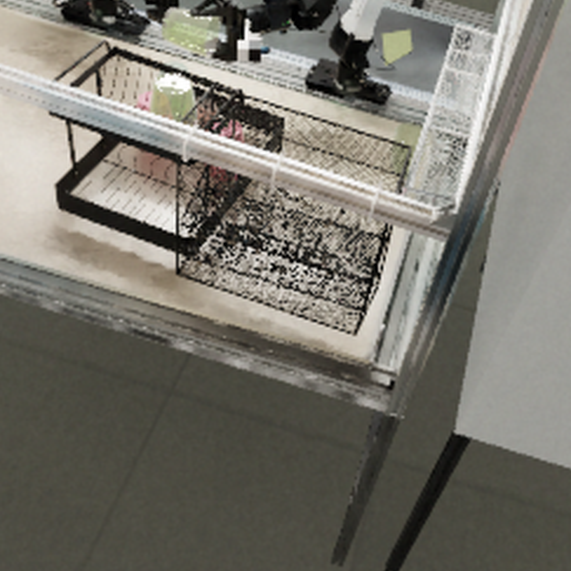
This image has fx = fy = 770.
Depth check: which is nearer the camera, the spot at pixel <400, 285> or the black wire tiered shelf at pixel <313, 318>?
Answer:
the black wire tiered shelf at pixel <313, 318>
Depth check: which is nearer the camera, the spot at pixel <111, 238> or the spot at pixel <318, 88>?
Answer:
the spot at pixel <111, 238>
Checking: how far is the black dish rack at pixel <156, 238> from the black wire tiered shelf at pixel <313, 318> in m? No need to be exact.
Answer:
roughly 0.3 meters
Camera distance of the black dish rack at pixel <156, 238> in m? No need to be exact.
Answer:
roughly 1.4 meters
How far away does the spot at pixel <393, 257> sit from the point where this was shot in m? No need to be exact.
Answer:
roughly 1.5 meters
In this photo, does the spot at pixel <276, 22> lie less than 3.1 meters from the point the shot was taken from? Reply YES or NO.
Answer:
YES
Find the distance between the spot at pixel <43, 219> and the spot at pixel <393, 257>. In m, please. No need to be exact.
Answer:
roughly 0.7 meters
